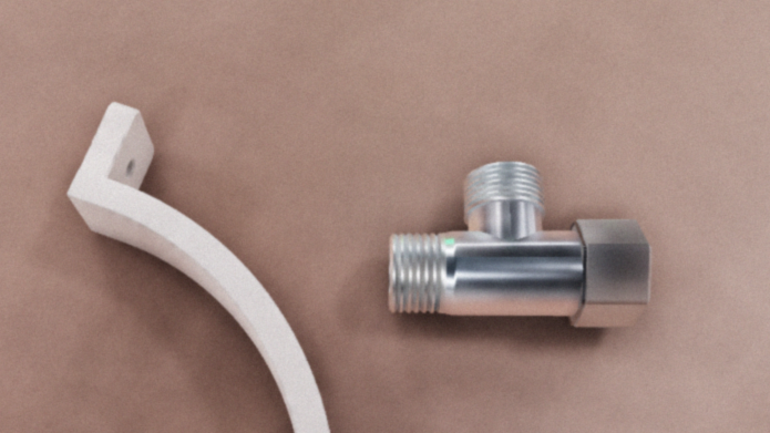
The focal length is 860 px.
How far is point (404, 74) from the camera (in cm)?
23.6
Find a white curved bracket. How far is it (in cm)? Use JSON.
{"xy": [156, 225], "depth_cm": 20.0}
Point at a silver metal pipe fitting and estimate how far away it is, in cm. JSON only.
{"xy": [463, 278], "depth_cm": 20.0}
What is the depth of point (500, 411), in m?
0.212
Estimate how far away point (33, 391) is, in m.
0.216
